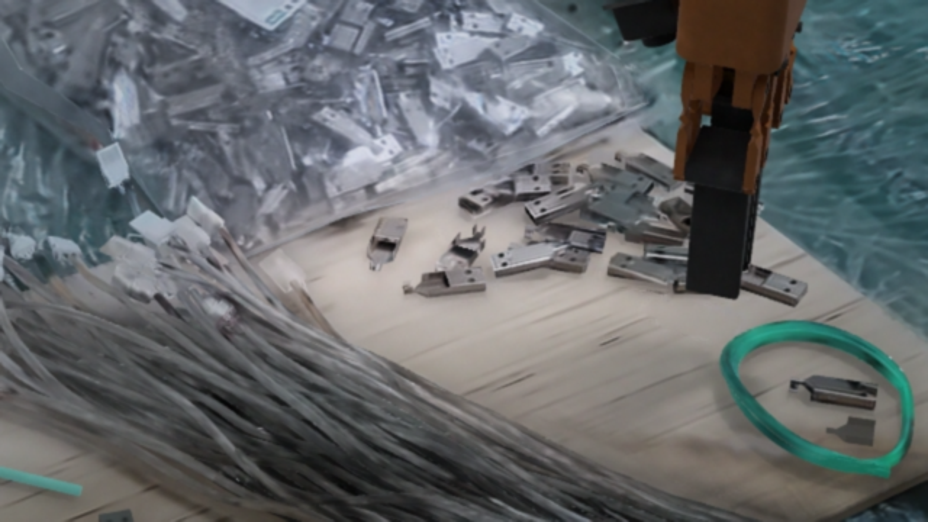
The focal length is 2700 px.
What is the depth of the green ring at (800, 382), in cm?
112.4
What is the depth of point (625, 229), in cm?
117.7
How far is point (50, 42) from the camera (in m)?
1.24
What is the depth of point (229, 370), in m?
1.05
